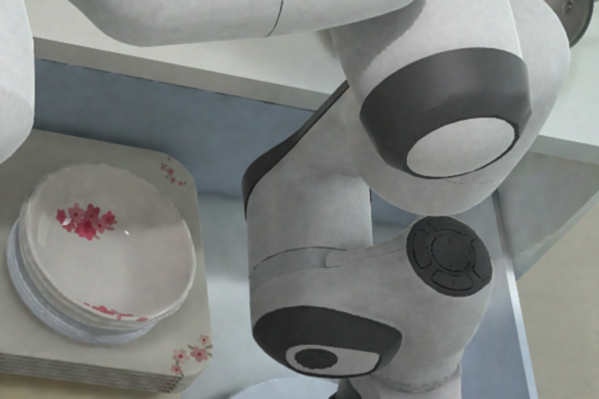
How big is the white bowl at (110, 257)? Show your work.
Physical size ≈ 15.9 cm
Edge pixels: (27, 201), (191, 283)
Size in the image = sqrt((191 - 27)^2 + (283 - 201)^2) = 183 px
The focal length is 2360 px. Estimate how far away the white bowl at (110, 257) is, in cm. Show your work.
Depth = focal length * physical size / size in the image = 2360 * 15.9 / 183 = 205.0 cm
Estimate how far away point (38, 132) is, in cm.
213.5
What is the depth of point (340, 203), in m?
1.775
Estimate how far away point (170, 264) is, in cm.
209.2
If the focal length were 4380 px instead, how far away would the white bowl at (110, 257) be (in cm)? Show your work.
Depth = focal length * physical size / size in the image = 4380 * 15.9 / 183 = 380.6 cm
